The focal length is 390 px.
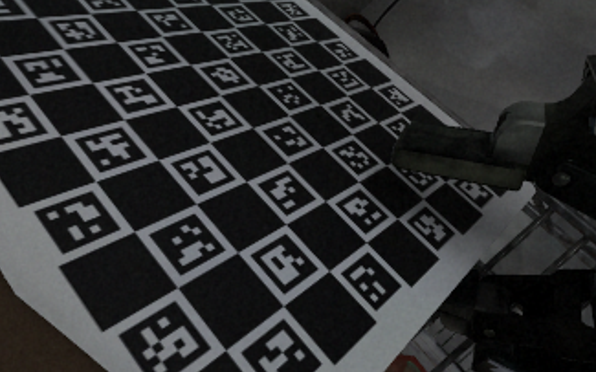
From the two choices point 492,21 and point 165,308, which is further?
point 492,21

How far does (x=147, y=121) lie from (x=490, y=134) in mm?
111

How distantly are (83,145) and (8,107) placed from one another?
0.082 ft

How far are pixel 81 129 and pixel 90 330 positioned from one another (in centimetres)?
6.5

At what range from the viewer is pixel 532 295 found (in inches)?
5.97

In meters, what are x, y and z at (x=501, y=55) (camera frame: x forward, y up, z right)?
(0.959, 0.291, 0.464)

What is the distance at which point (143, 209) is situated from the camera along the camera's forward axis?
0.11 metres

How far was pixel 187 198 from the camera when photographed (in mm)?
116

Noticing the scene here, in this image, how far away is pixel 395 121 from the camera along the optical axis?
7.45 inches

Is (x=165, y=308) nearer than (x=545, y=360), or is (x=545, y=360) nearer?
(x=165, y=308)

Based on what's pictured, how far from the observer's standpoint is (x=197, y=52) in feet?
0.56

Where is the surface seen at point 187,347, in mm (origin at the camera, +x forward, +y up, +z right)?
(87, -38, -26)

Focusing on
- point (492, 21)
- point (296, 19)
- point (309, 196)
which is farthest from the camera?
point (492, 21)

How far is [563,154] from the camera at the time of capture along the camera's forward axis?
104mm

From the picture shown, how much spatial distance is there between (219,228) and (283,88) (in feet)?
0.27

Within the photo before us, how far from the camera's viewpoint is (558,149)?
0.351ft

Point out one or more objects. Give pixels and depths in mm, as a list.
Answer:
- checkerboard patterned board (171, 105): 142 mm

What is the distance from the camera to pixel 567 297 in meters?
0.14
